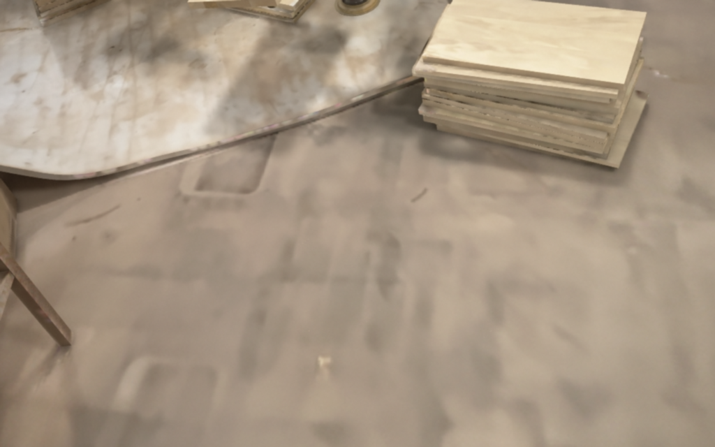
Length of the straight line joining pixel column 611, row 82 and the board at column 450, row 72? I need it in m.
0.35
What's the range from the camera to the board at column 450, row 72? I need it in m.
1.69
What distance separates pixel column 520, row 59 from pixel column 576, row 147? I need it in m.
0.23
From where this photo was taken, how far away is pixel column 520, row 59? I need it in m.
1.66
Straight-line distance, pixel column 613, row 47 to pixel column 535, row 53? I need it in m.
0.16
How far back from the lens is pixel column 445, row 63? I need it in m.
1.71
